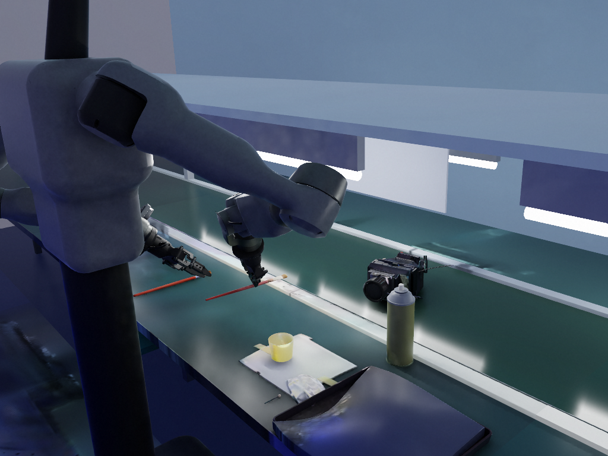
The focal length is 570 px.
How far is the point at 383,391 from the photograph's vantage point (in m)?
1.172

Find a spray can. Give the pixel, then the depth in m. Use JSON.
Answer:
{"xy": [396, 326], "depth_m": 1.298}

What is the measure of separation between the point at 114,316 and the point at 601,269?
149.4cm

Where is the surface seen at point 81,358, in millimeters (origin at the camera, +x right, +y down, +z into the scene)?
(-460, 270, 1178)

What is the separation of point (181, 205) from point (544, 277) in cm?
165.1

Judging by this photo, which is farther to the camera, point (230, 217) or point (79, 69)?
point (230, 217)

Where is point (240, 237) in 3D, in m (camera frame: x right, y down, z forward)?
(-0.146, 0.023, 1.316)

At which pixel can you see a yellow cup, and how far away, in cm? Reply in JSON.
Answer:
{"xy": [280, 348], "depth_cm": 134.3}

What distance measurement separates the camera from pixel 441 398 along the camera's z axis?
3.969 feet

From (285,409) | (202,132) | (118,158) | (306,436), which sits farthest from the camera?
(285,409)

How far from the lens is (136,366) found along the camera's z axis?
1220mm

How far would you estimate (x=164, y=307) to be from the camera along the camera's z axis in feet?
5.497

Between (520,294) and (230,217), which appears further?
(520,294)

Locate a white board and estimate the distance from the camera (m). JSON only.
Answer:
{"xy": [322, 358], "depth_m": 1.372}

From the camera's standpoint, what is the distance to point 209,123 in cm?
91.2

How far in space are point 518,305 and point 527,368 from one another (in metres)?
0.332

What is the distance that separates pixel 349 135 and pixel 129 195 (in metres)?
0.489

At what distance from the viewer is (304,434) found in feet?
3.506

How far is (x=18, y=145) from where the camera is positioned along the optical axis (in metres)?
1.028

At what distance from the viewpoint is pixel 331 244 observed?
2.140 meters
